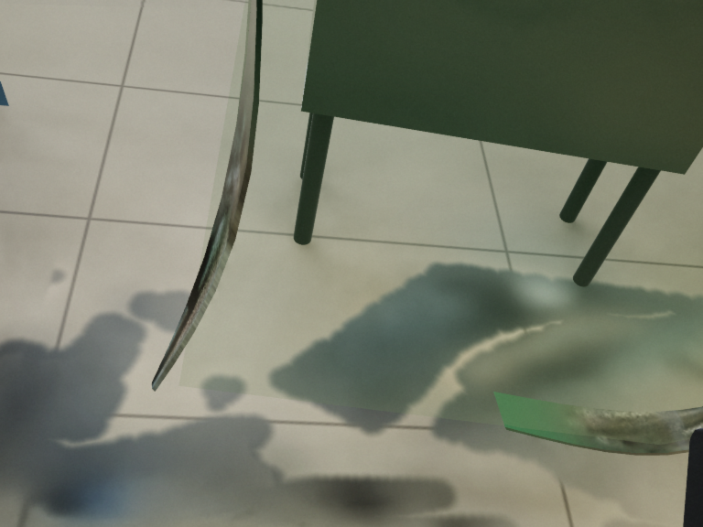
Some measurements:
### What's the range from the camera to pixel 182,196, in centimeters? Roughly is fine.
118 centimeters

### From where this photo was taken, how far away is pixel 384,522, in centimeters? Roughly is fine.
89 centimeters

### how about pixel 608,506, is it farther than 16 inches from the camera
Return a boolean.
true

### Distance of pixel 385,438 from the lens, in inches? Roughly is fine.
38 inches

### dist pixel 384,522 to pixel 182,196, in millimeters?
585 millimeters

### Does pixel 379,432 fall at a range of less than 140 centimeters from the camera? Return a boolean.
true

